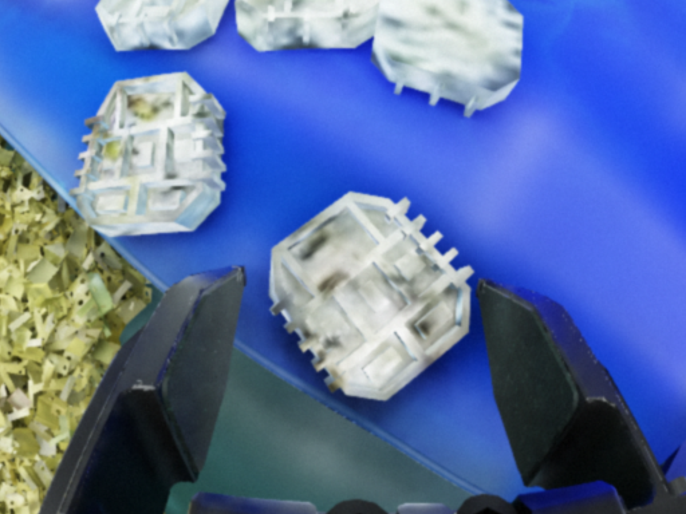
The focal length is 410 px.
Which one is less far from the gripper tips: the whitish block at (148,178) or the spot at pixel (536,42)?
The whitish block at (148,178)
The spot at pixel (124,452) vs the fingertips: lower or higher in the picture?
Lower
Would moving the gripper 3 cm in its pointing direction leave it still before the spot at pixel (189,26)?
Yes
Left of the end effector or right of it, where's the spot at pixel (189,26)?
Left
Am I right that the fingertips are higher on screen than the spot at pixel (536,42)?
No
